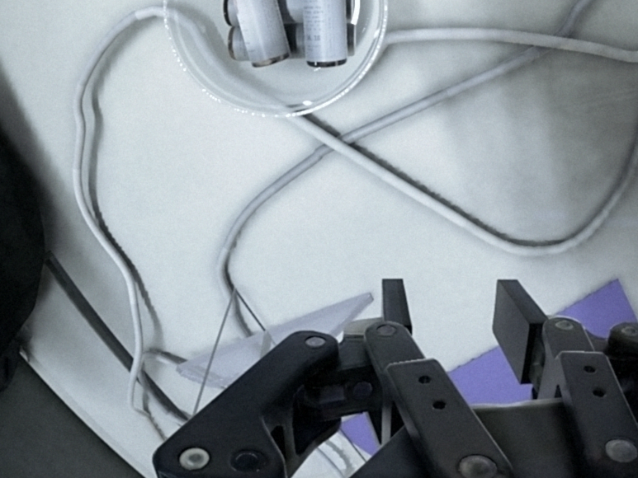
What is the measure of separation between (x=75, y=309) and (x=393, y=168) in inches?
13.54

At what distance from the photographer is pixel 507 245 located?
1.110ft

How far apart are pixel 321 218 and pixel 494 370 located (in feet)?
0.736

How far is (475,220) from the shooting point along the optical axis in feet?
1.134

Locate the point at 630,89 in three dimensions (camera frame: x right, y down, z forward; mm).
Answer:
(217, -106, 276)

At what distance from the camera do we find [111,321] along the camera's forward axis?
44.7 centimetres

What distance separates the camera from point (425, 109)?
300 mm

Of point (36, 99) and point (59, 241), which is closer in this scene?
point (36, 99)

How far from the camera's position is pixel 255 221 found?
367 millimetres

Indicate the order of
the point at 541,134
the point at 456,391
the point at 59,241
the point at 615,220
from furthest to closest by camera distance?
the point at 59,241
the point at 615,220
the point at 541,134
the point at 456,391

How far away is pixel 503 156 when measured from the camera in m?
0.317

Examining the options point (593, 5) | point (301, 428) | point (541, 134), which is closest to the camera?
point (301, 428)

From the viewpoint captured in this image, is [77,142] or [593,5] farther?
[77,142]

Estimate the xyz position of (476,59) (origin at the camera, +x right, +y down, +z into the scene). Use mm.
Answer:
(100, -117, 284)

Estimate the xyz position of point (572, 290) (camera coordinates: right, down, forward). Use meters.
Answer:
(0.216, 0.046, 0.369)

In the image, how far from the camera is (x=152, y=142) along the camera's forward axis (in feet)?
1.124

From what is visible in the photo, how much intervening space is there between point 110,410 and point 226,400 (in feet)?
1.741

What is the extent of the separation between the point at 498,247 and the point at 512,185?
0.048 meters

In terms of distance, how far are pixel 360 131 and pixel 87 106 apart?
0.210 m

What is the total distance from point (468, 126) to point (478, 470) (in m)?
0.280

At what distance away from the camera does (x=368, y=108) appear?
1.022 ft

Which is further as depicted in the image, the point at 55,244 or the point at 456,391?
the point at 55,244

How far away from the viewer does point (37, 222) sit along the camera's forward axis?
1.191 feet
